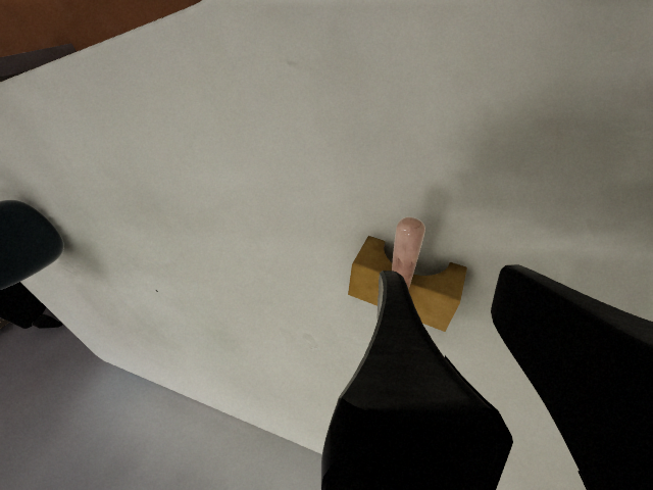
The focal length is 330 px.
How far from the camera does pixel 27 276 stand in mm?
396

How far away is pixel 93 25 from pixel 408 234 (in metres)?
1.521

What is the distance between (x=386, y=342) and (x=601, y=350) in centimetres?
4.9

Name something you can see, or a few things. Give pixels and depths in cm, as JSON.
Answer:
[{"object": "spoon", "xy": [401, 253], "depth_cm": 14.9}]

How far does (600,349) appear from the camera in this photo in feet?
0.240

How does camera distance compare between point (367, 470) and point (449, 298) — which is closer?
point (367, 470)

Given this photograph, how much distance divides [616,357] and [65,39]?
5.792 ft

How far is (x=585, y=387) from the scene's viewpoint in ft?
0.256

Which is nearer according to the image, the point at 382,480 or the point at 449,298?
the point at 382,480

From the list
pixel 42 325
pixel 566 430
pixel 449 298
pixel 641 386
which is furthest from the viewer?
pixel 42 325

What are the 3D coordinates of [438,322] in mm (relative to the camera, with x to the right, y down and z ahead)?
(61, 42, 182)

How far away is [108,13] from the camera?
3.591 ft

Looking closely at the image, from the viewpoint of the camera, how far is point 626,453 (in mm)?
67

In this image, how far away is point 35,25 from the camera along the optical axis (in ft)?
4.167

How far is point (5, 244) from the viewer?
0.364m

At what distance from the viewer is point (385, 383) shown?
53 mm

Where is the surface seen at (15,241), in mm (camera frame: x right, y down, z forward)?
(-348, -4, 370)
